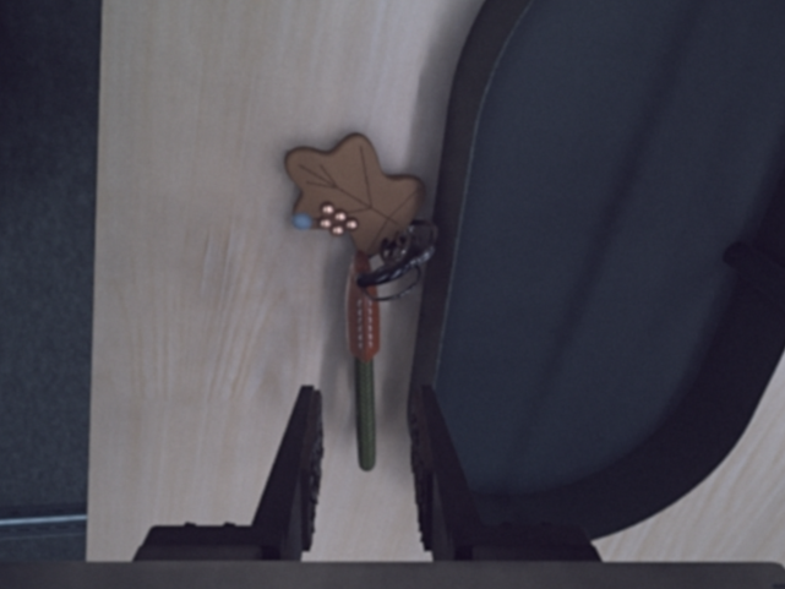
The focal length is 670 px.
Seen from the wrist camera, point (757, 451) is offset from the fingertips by 8.8 inches to the right.
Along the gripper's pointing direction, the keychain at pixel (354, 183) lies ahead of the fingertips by 1.6 inches.
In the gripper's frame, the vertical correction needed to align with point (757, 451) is 3.9 inches down.
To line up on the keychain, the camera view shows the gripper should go up.
